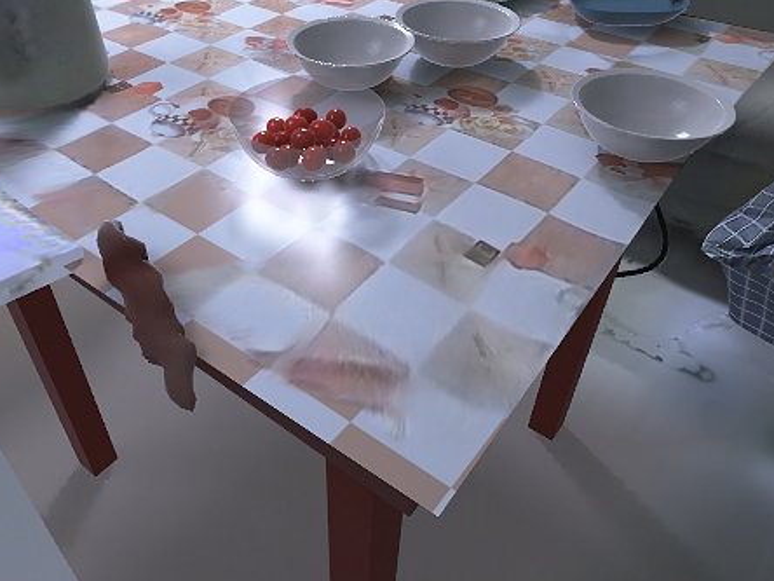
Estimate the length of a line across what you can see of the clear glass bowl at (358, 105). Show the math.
Physical span: about 12.8 cm
Opposite edges: (232, 128), (381, 128)
Span in the image = 381 - 232 = 149 px
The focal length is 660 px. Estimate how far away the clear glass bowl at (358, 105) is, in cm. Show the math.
Depth = focal length * physical span / span in the image = 660 * 12.8 / 149 = 56.7 cm
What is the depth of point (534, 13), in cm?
87.3
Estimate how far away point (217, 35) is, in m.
0.827
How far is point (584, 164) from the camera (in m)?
0.593
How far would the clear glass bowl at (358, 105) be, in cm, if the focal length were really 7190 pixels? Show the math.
Depth = focal length * physical span / span in the image = 7190 * 12.8 / 149 = 617.7 cm
